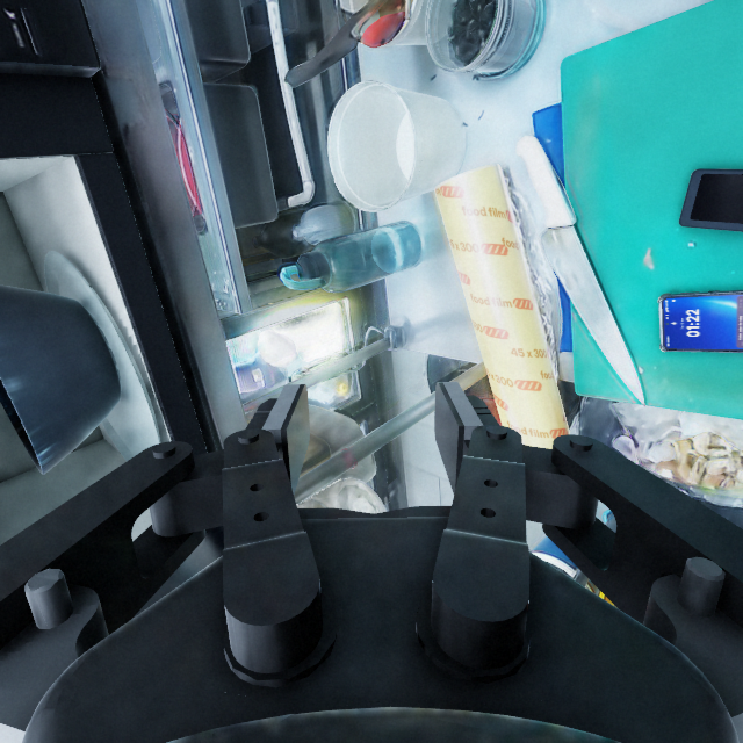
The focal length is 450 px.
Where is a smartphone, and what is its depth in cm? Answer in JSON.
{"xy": [721, 324], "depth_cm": 55.2}
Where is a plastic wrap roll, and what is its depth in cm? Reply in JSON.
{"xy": [514, 343], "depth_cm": 69.2}
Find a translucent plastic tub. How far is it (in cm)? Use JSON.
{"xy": [373, 135], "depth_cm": 77.2}
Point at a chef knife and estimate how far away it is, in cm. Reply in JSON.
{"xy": [608, 340], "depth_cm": 66.0}
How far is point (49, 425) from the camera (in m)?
0.34
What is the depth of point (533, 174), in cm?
63.6
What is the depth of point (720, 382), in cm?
58.5
